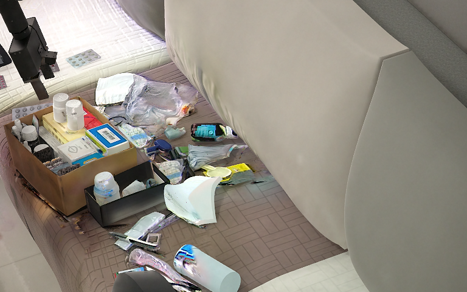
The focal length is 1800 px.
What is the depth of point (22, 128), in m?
4.097
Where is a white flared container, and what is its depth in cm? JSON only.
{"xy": [182, 204], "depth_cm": 391.8}
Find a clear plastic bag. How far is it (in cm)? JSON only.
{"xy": [156, 98], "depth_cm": 423.7}
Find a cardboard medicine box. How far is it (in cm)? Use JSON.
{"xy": [69, 193], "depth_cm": 393.9}
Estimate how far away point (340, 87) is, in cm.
357.3
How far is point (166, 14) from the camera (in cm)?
427.1
